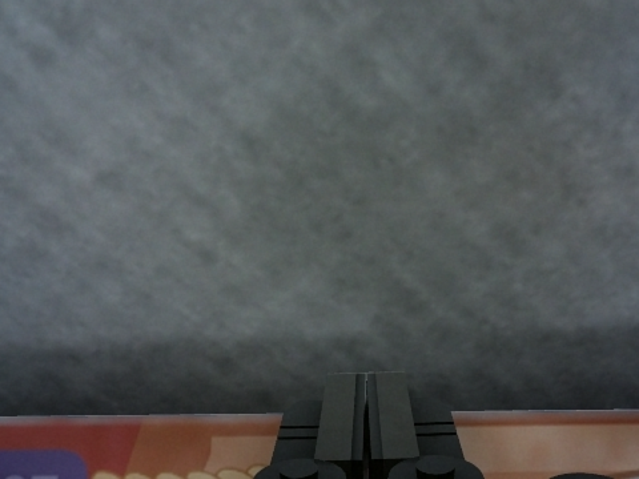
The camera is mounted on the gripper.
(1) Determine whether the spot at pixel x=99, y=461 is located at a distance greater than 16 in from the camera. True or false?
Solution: False.
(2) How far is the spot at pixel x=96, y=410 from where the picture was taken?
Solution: 7.8 in.
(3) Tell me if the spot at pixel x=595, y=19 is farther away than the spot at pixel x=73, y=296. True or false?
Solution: False.
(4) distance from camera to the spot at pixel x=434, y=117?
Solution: 6.0 in.
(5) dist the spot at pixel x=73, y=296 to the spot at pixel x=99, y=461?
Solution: 1.4 in.
